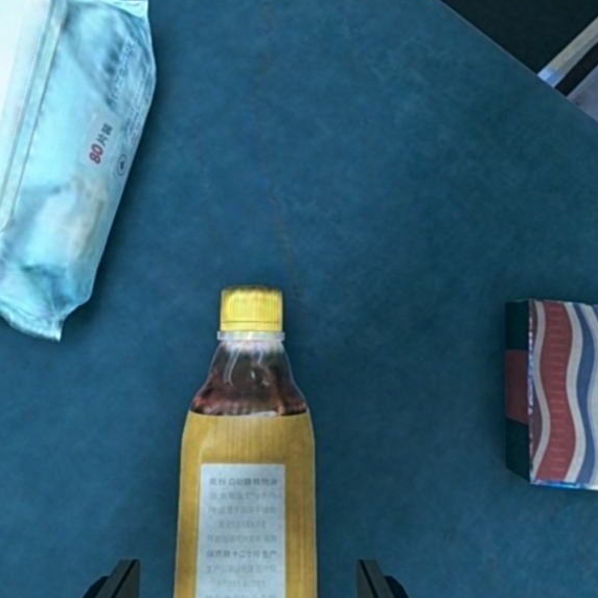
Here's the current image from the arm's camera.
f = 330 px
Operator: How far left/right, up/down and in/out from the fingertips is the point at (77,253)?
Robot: left by 88 millimetres; up by 138 millimetres; forward by 16 millimetres
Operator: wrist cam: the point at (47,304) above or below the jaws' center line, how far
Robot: up by 111 millimetres
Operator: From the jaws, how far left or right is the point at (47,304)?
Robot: left by 98 millimetres
